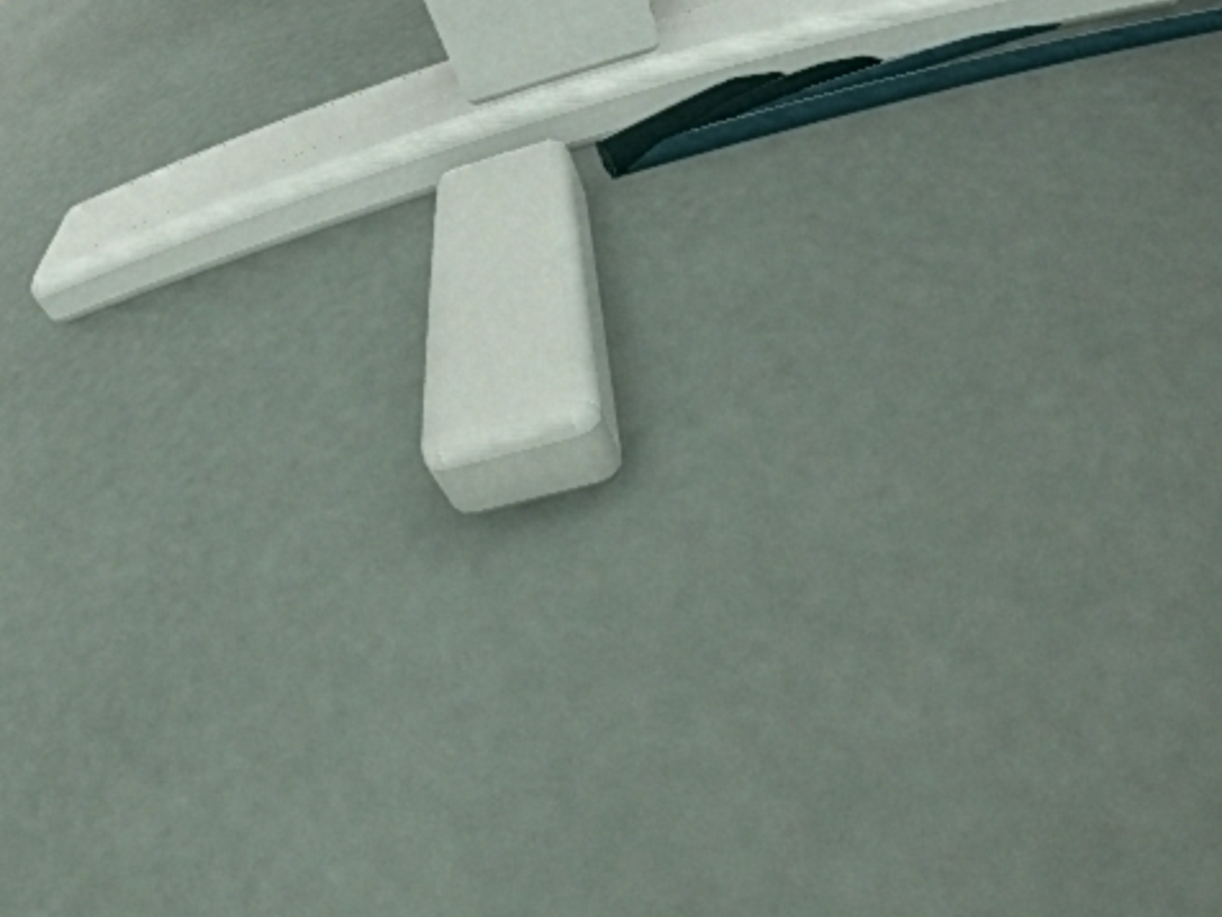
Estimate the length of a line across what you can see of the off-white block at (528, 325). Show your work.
True span ≈ 5.3 cm
Edge pixels: (426, 340), (602, 316)
Span in pixels = √((602 − 426)² + (340 − 316)²) = 178 px
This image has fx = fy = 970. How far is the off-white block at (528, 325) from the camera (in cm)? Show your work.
Depth = focal length × true span ÷ span in pixels = 970 × 5.3 ÷ 178 = 28.9 cm
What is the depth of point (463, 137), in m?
0.37
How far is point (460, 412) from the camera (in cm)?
25.7
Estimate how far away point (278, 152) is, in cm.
40.2
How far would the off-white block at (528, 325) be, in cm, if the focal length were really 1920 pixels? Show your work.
Depth = focal length × true span ÷ span in pixels = 1920 × 5.3 ÷ 178 = 57.2 cm
